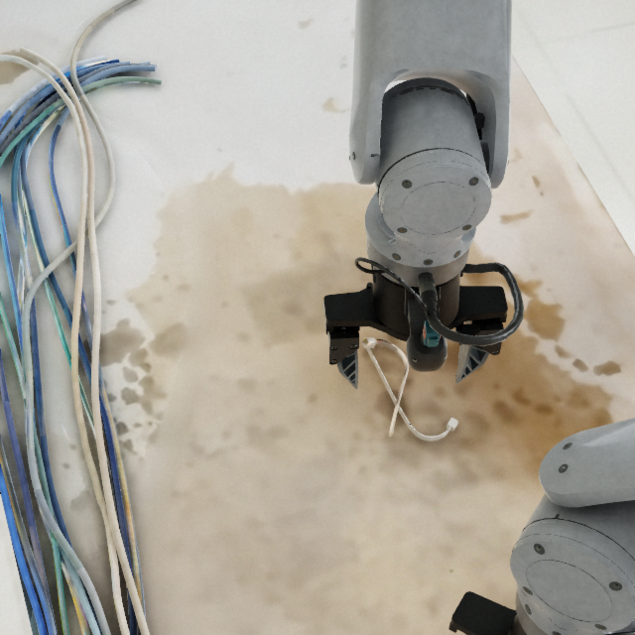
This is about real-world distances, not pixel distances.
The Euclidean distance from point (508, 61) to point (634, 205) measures 1.45 meters.
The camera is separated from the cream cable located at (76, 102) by 1.48 meters.
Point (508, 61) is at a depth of 1.04 meters.
